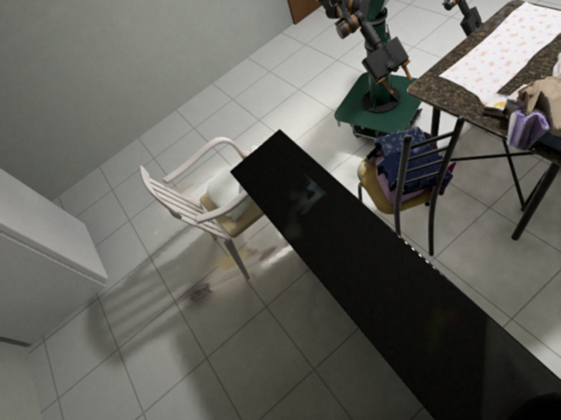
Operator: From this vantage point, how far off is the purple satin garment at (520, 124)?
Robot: About 1.25 m.
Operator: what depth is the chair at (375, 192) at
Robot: Approximately 1.68 m.
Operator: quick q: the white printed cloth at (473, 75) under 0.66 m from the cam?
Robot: No.
